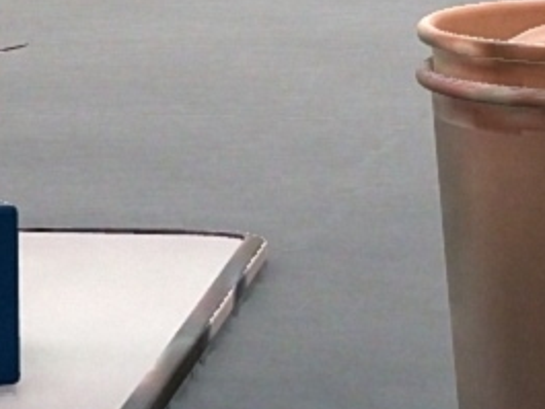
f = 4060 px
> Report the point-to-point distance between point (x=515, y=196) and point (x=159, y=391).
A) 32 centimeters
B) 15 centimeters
B)
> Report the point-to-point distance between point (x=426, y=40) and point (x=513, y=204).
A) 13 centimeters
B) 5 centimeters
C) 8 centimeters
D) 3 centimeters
D)
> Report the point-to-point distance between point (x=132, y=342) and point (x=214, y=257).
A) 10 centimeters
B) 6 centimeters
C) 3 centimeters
A)
